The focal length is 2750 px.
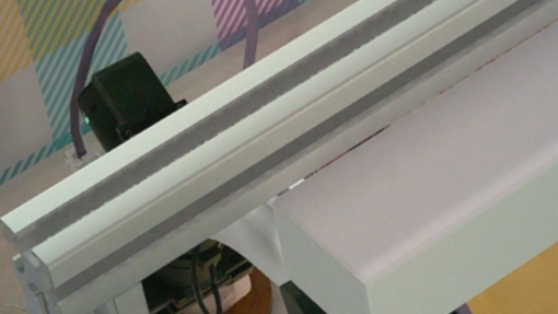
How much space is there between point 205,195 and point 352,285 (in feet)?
0.189

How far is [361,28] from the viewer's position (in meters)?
0.921

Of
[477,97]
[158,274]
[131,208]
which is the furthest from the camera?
[158,274]

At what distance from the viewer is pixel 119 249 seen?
88.9cm

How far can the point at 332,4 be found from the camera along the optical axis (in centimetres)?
241.6

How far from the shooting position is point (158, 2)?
92.69 inches

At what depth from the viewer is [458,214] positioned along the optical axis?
0.894m

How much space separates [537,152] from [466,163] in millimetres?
24

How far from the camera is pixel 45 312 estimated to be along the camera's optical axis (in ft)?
2.952

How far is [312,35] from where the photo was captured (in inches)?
36.16

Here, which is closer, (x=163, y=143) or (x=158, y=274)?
(x=163, y=143)

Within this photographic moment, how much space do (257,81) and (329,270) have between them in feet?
0.220

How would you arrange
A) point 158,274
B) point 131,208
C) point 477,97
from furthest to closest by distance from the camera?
point 158,274 > point 477,97 > point 131,208

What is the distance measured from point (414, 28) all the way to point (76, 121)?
0.991 metres

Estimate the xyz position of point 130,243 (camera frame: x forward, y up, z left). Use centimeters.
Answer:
(89.0, -2.8, 4.8)

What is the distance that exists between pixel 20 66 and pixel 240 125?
4.655 ft

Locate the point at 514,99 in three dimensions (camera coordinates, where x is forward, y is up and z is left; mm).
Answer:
(928, 20, -80)

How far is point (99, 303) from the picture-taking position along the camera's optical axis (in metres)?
0.884

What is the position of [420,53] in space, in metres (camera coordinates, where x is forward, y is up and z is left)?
(0.915, 0.035, -0.047)

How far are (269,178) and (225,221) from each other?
20 mm

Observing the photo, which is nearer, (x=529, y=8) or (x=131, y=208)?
(x=131, y=208)

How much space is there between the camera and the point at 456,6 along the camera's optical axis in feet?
3.015
